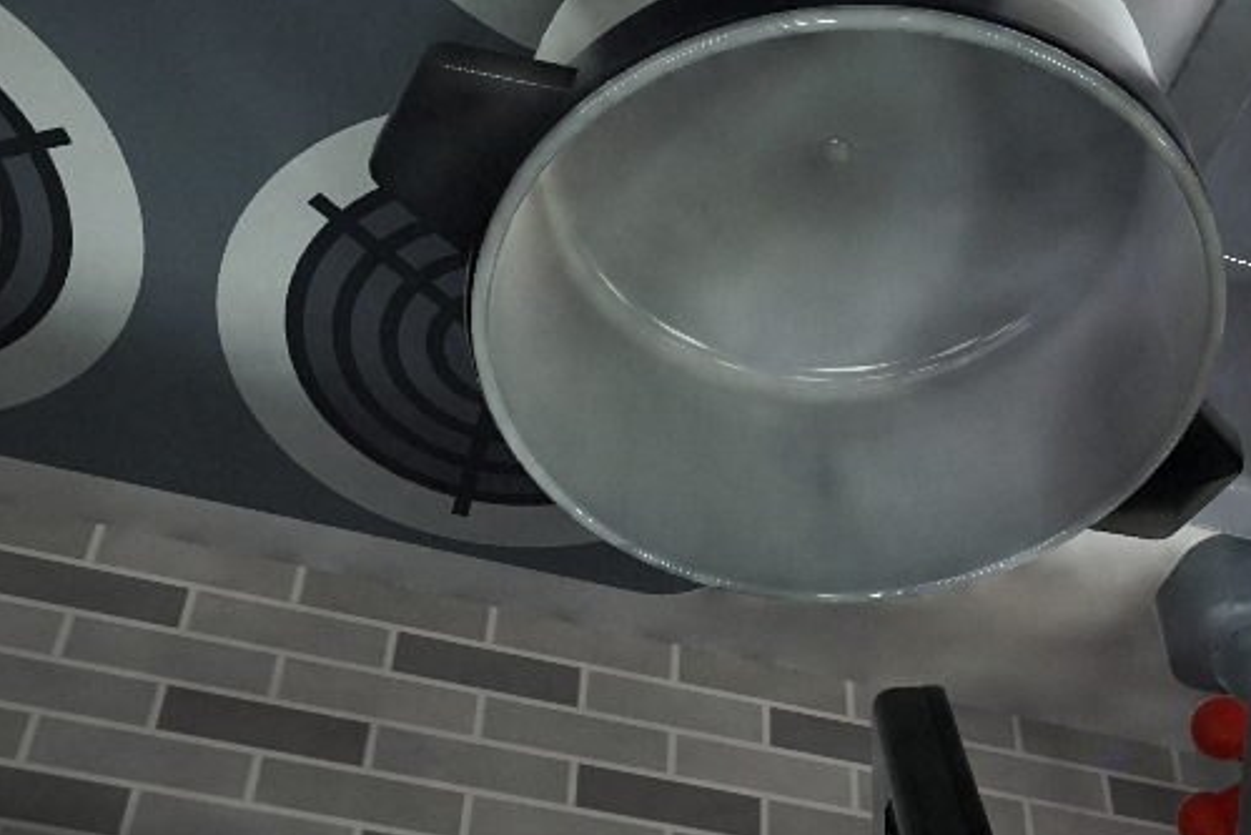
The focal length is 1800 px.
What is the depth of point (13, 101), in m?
0.331
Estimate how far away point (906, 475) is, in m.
0.359
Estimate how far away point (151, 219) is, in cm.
35.1
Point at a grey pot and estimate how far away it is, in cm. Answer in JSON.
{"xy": [710, 257], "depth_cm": 35.5}
